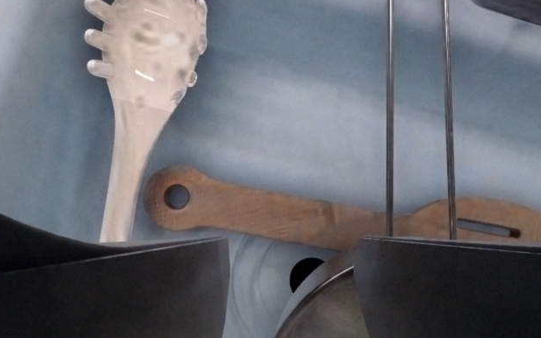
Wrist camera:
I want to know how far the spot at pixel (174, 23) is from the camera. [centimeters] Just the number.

13.2

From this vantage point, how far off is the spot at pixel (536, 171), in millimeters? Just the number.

165

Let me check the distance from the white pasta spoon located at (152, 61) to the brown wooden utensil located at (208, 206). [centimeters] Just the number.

5.6

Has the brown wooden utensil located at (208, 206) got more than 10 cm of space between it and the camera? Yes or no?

Yes.

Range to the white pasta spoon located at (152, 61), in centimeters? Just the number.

13.5

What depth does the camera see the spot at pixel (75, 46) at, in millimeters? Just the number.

130

